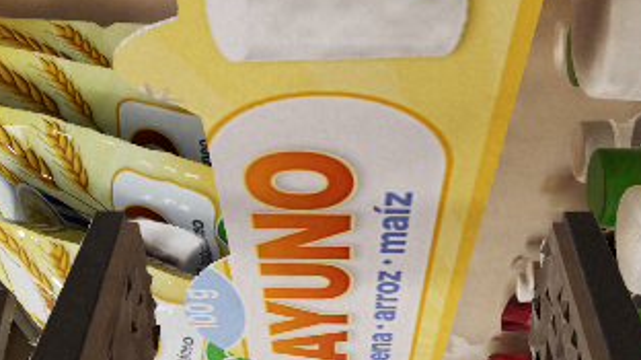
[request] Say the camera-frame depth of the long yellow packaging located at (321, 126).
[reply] 11.5 centimeters
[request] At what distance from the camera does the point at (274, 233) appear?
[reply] 14.0 centimeters
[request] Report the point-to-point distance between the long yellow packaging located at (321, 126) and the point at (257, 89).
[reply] 1.1 centimeters
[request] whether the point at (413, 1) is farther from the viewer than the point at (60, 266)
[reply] no
